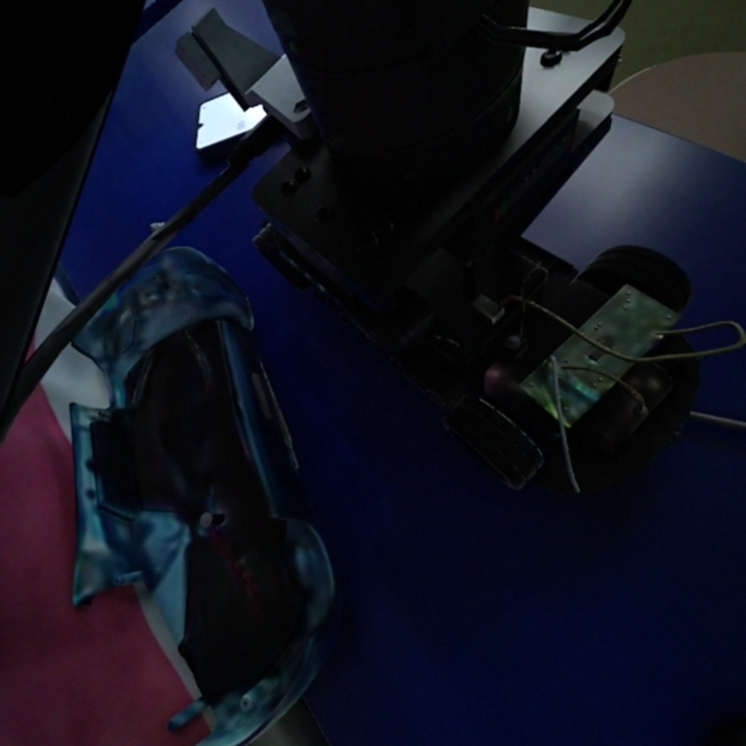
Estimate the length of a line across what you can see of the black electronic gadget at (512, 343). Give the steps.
True size ≈ 10.3 cm
Edges: (446, 411), (606, 248)
Size in the image = √((606 - 446)² + (411 - 248)²) = 228 px
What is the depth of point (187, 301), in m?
0.26
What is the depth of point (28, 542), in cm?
17.2
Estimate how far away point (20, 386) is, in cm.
8.9
